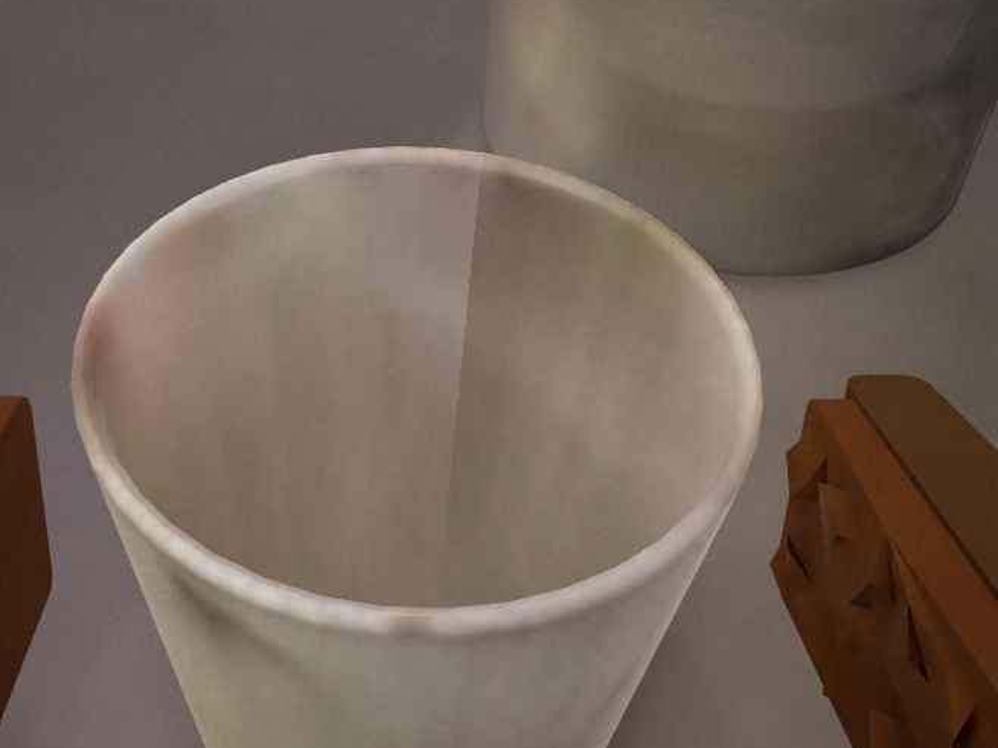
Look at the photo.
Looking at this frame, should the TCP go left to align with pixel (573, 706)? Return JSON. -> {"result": false}
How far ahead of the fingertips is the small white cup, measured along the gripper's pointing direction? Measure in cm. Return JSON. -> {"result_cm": 8}
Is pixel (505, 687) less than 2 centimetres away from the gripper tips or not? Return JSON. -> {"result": false}
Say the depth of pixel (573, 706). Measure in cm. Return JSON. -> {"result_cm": 10}
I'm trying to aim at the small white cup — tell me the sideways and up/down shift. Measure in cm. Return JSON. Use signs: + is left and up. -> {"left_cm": 0, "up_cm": -5}
